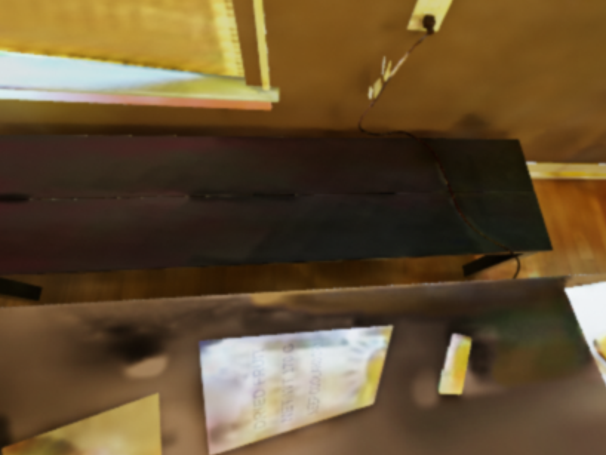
### how far the small rectangular block @ (451, 375) from the snack packet @ (270, 397)
Report lengths in inches. Digits only.
10.6

### How long is the snack packet @ (270, 397) at its longest point, in inches? Digits only.
9.6

### please estimate depth for the wall socket @ (433, 3)
Report lengths in inches. Digits only.
30.7

